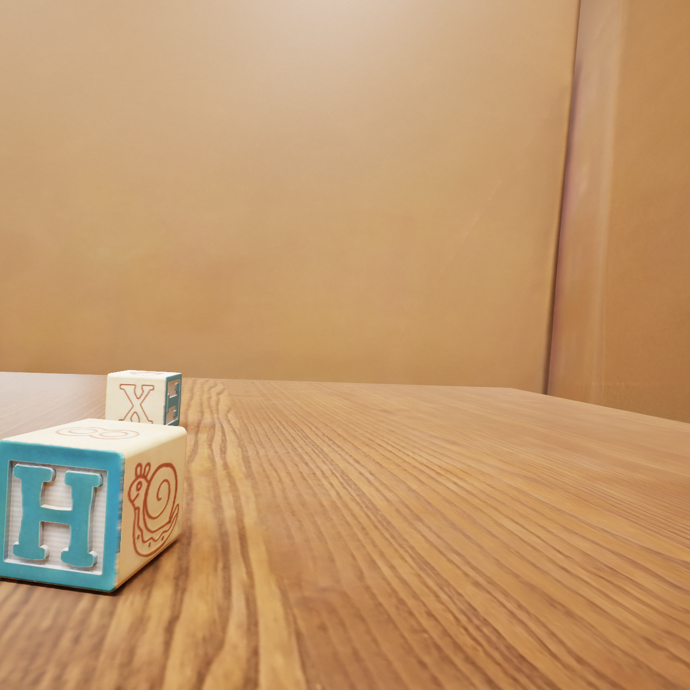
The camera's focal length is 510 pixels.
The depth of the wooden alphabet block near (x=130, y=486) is 10.9cm.
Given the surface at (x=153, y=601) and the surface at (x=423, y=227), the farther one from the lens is the surface at (x=423, y=227).
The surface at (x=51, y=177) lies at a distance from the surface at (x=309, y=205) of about 27.0cm.
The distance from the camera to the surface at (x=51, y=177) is 52.1cm.
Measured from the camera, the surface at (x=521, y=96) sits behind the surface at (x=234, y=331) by 9.0cm.
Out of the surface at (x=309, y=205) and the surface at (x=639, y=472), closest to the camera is the surface at (x=639, y=472).
